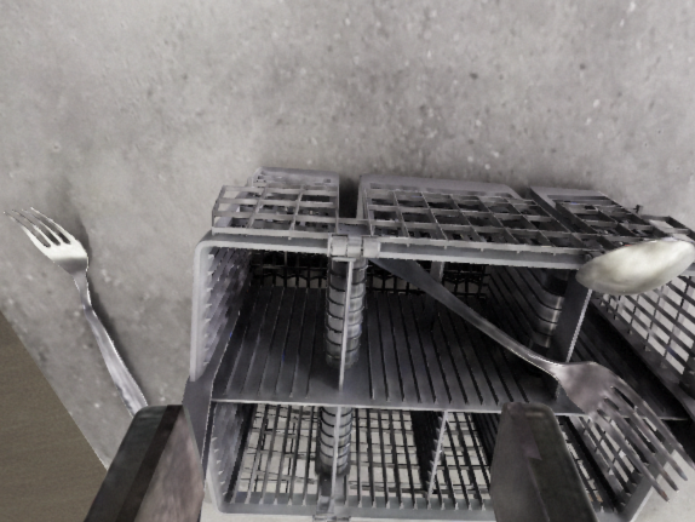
The gray basket at pixel x=534, y=287 and the silver spoon at pixel x=596, y=275: which one is nearer to the camera? Reply in plain English.
The closer one is the silver spoon.
Which of the surface at x=159, y=322 and the polished fork at pixel x=586, y=395 is at the front, depth-wise? Reply in plain English.
The polished fork at pixel x=586, y=395, I think.
The silver fork at pixel x=79, y=261 — depth? Reply in plain English.
Maybe 319 millimeters.
Can you tell how far the surface at x=257, y=333 is from the camera? Reply in plain English.
I'd estimate 267 millimeters.
Would you say the surface at x=188, y=320 is behind the surface at x=453, y=41, depth-wise, from the camera's view?
yes
I'd like the distance from the camera to the surface at x=460, y=336. Reply in plain English.
Around 278 millimeters.
I'd like the distance from the camera to the surface at x=378, y=320. Reply in plain English.
Estimated at 286 millimeters.
